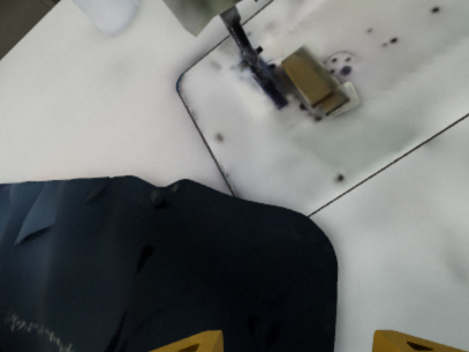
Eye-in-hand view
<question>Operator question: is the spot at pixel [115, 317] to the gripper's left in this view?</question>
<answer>Yep.</answer>
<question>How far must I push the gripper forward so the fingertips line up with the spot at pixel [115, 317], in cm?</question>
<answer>Roughly 10.0 centimetres.</answer>
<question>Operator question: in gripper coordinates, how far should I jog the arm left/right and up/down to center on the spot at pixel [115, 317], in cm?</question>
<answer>12.5 centimetres to the left / 7.7 centimetres down.</answer>
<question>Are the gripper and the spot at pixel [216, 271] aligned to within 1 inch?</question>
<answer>Nope.</answer>
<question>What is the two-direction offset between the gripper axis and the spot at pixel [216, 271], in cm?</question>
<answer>4.4 centimetres to the left / 3.0 centimetres down.</answer>
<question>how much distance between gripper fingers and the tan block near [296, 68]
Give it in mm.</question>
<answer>Roughly 178 millimetres.</answer>
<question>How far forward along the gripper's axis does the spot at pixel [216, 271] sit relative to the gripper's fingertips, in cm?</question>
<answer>Roughly 8.8 centimetres.</answer>
